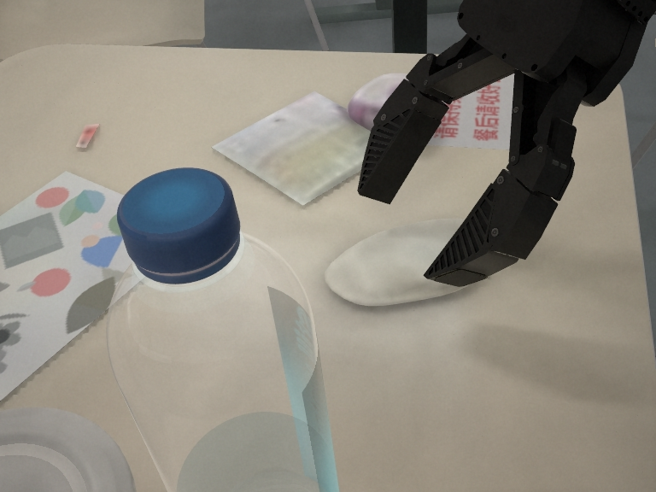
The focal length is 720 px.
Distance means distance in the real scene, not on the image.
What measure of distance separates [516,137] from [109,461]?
25.2 centimetres

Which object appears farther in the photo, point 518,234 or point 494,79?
point 494,79

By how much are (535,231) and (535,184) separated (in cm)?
2.8

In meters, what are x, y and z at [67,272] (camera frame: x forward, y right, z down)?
(0.480, -0.175, 0.017)

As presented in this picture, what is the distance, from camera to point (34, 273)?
18.97 inches

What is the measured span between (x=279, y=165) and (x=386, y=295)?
6.28 inches

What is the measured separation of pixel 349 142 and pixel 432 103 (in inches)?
4.89

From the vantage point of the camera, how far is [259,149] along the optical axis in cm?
56.0

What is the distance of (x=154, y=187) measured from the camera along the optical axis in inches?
7.76

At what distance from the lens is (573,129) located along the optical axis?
36.7 cm

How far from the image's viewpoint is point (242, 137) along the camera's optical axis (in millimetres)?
577

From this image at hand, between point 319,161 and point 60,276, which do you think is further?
point 319,161

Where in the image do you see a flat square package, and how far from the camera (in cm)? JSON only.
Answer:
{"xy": [307, 127], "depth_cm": 57.3}

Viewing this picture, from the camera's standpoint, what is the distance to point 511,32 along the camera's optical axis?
36.8cm

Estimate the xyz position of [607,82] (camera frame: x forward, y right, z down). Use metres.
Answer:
(0.372, 0.145, -0.085)

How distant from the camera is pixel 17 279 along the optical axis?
47.9 cm

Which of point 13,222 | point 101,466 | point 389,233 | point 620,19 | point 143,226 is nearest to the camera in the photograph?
point 143,226

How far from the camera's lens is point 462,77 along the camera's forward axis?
16.53 inches
